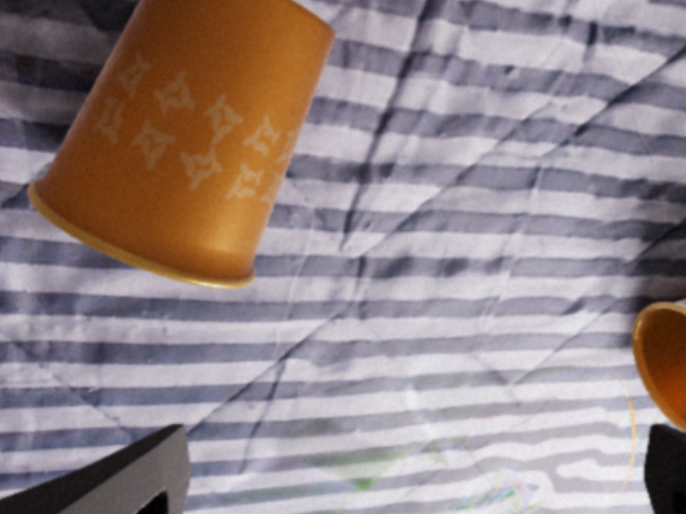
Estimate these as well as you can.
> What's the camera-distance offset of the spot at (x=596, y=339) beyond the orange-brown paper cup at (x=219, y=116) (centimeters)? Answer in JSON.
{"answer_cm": 16}
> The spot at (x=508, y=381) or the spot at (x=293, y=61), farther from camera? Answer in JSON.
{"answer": "spot at (x=508, y=381)"}
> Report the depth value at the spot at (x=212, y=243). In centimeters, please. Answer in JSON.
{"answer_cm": 20}
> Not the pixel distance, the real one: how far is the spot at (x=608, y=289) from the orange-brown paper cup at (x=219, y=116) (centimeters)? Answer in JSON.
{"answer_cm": 23}
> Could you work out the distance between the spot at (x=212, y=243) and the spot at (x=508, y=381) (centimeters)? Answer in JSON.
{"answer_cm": 20}
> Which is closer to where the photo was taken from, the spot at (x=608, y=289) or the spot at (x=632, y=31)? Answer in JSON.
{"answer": "spot at (x=632, y=31)"}
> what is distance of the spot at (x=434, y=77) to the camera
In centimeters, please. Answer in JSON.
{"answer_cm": 26}
